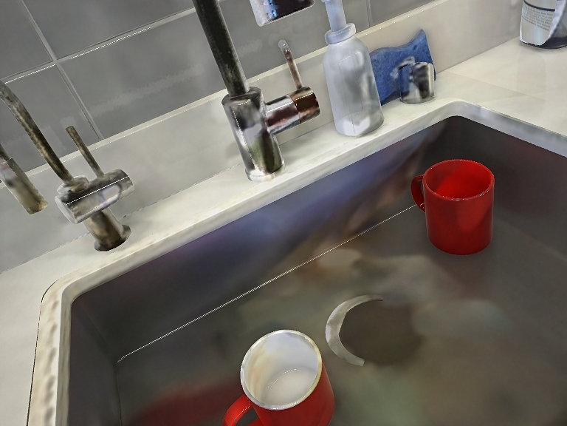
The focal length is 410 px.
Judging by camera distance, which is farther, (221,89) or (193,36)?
(221,89)

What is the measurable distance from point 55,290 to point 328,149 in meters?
0.377

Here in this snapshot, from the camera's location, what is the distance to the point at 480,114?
54.3 centimetres

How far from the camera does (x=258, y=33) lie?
529 mm

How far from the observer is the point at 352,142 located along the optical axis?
1.822ft

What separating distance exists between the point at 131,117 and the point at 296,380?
0.375 meters

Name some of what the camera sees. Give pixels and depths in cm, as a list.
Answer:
- red cup (294, 363): 47.3 cm
- faucet handle (303, 100): 51.1 cm
- red mug (451, 219): 51.8 cm
- soap dispenser (355, 66): 51.1 cm

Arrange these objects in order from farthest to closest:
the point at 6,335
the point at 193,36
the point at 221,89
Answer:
1. the point at 221,89
2. the point at 193,36
3. the point at 6,335

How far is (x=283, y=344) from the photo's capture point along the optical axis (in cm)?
45.1

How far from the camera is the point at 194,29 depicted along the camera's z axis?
49.8 centimetres

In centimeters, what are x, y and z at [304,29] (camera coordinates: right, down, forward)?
(2.8, -24.5, 54.9)

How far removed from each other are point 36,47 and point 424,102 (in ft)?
1.613

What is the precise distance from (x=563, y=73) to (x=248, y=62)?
420 millimetres

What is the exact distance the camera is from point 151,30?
1.576 ft

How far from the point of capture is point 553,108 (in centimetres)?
49.2

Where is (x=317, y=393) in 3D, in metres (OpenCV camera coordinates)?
(0.032, 0.169, 0.387)

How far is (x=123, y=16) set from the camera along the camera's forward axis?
463mm

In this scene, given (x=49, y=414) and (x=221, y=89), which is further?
(x=221, y=89)
